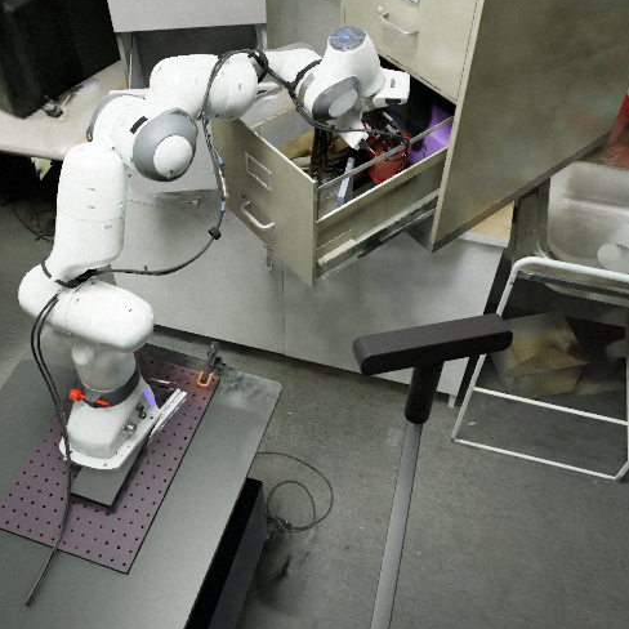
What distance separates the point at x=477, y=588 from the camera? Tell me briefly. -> Approximately 215 cm.
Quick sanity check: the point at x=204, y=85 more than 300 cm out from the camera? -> no
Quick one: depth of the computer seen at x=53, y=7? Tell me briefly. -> Depth: 221 cm.
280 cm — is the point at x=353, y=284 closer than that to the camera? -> yes
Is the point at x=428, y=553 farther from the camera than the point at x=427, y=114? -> yes
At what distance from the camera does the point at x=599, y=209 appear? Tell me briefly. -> 208 cm from the camera.
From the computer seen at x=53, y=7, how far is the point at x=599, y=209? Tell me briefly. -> About 179 cm, straight-line.
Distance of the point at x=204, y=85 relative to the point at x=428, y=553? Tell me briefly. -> Straight line: 162 cm.
